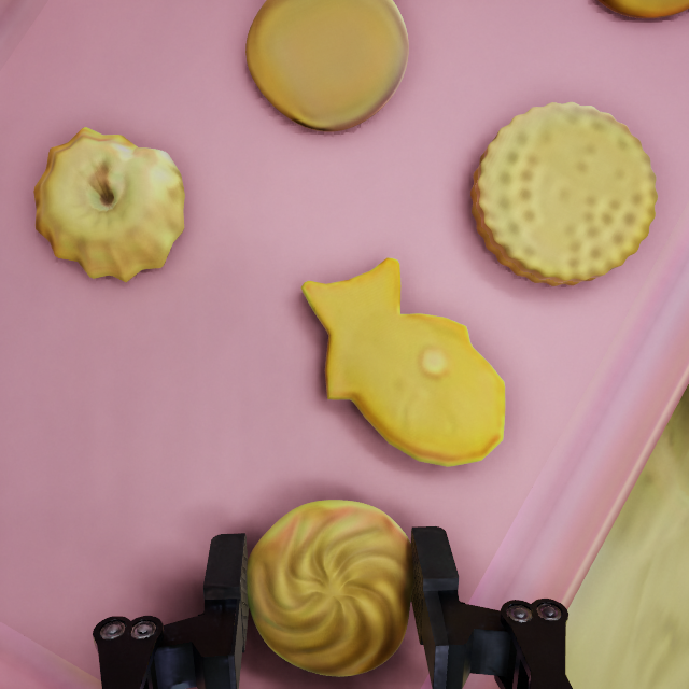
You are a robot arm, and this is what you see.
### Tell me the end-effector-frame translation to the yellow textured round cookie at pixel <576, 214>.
right 2.6 inches / up 2.8 inches / forward 2.0 inches

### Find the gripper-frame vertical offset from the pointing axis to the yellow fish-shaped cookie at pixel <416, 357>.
up 1.5 inches

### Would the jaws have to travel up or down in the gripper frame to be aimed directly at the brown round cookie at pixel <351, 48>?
up

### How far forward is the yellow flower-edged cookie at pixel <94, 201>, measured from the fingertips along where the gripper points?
2.3 inches

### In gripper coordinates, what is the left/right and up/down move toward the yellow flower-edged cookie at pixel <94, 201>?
left 2.3 inches / up 2.9 inches

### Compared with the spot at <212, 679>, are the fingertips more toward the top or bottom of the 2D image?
top

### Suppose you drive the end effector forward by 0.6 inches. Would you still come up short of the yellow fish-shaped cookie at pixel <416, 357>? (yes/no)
yes

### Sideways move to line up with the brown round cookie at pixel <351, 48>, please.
right 0.4 inches

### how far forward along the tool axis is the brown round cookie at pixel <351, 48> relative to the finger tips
3.0 inches

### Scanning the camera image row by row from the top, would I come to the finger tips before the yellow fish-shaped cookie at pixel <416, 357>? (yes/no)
no

